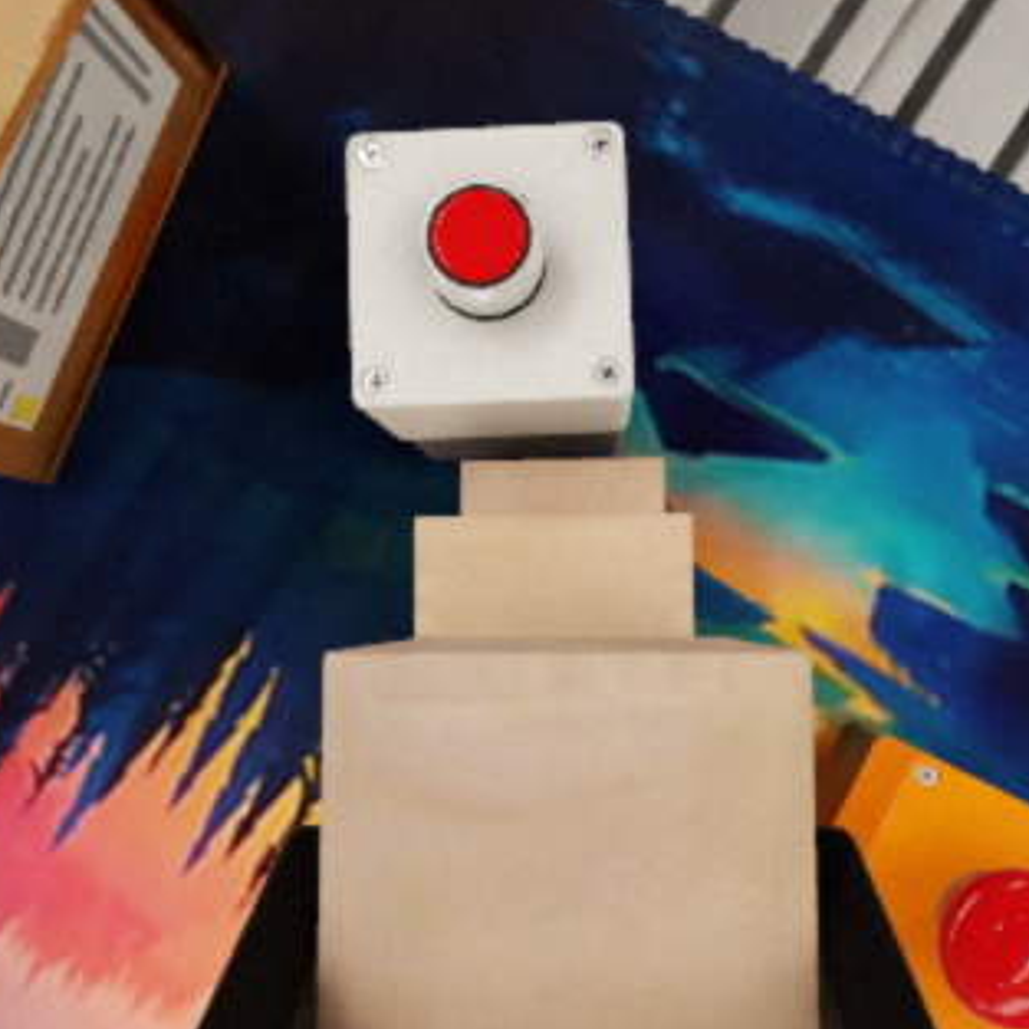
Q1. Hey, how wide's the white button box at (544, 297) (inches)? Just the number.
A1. 2.9

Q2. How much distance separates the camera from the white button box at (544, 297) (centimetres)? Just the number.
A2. 20.0

